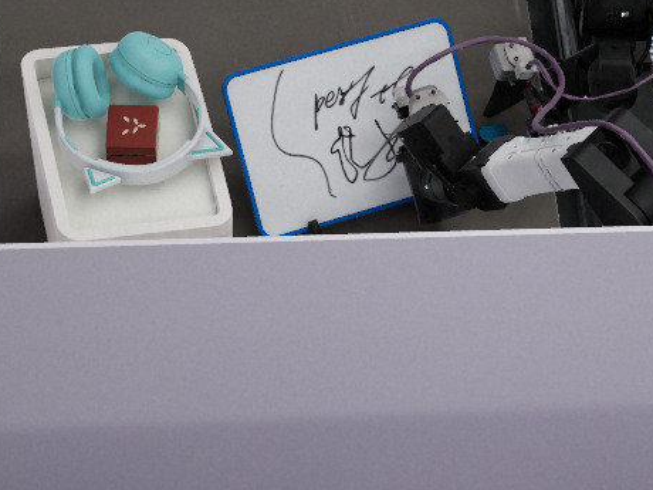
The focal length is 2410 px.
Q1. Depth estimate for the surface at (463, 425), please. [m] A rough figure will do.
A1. Roughly 2.1 metres.

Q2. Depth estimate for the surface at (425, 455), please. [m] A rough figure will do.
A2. Roughly 2.2 metres.

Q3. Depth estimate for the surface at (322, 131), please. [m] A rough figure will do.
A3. Roughly 2.9 metres.

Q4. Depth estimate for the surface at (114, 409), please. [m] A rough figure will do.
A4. Roughly 2.1 metres.

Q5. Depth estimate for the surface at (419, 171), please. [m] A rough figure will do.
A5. Roughly 2.9 metres.

